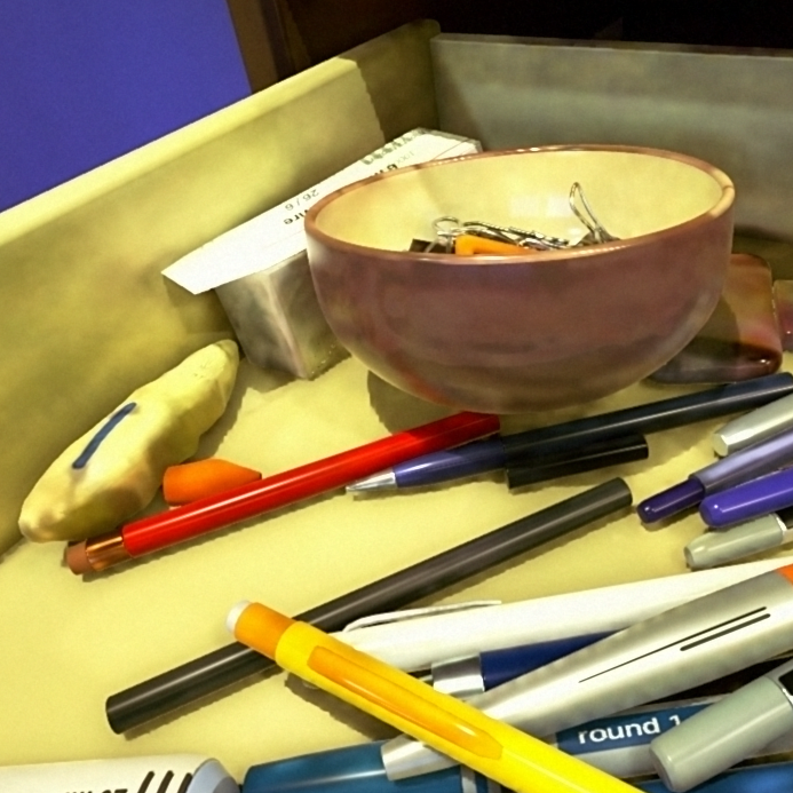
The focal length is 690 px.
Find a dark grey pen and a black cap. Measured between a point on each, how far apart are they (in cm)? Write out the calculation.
Dark grey pen: at (610, 501), depth: about 16.4 cm
Black cap: at (604, 450), depth: about 17.6 cm
Gap across the image: about 1.1 cm
Depth gap = 17.6 - 16.4 = 1.2 cm
Straight-line distance = sqrt(gap across the image^2 + depth gap^2) = sqrt(1.1^2 + 1.2^2) = 1.6 cm
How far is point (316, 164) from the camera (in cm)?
24.0
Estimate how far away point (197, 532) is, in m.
0.17
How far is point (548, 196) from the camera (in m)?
0.23
